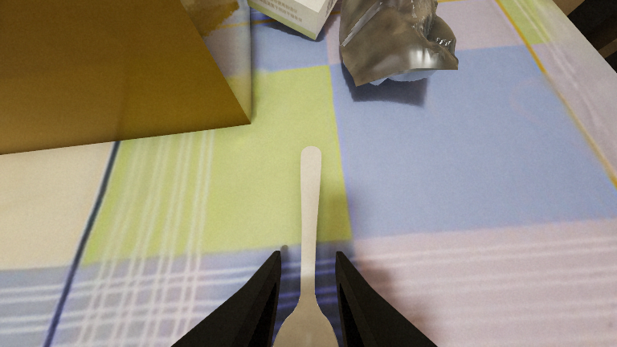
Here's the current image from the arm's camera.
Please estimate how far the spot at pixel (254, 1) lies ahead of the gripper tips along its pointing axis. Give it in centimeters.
12.7

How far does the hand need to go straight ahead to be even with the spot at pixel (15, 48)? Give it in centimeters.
1.0

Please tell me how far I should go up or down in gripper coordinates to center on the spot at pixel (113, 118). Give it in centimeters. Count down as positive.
-7.2

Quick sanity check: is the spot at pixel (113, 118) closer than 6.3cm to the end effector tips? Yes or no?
no

